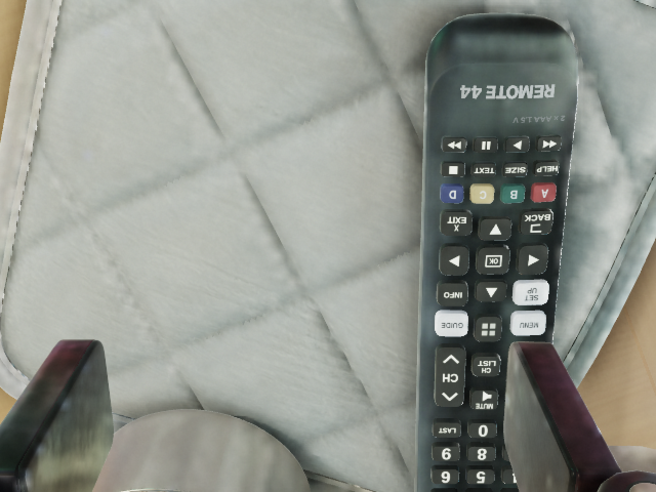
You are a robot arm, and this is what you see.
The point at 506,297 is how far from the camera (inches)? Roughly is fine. 9in
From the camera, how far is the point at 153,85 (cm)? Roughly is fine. 23cm
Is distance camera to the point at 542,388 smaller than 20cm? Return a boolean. true
